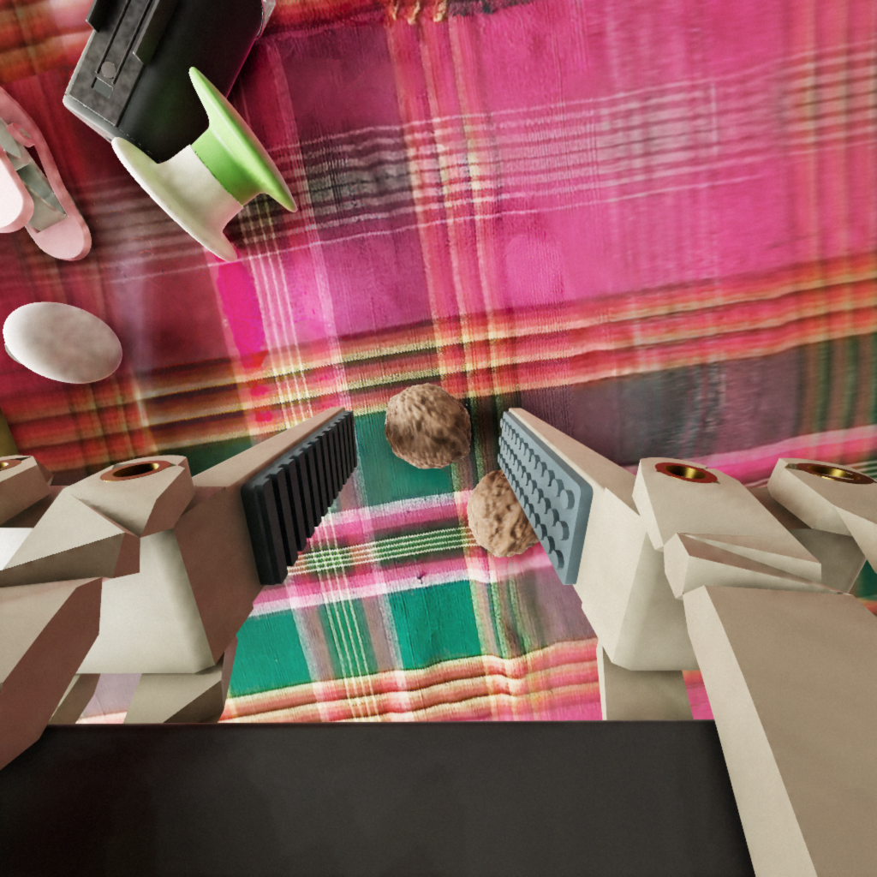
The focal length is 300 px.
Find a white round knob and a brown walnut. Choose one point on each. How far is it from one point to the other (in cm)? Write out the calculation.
White round knob: at (54, 326), depth ~ 9.4 cm
Brown walnut: at (414, 437), depth ~ 9.4 cm
Gap in the image plane ~ 12.0 cm
Depth gap = 9.4 - 9.4 = 0.0 cm
Total distance = sqrt(gap in the image plane**2 + depth gap**2) = sqrt(12.0**2 + 0.0**2) = 12.0 cm
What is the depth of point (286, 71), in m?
0.103
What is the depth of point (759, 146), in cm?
10.8
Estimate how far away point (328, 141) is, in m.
0.107
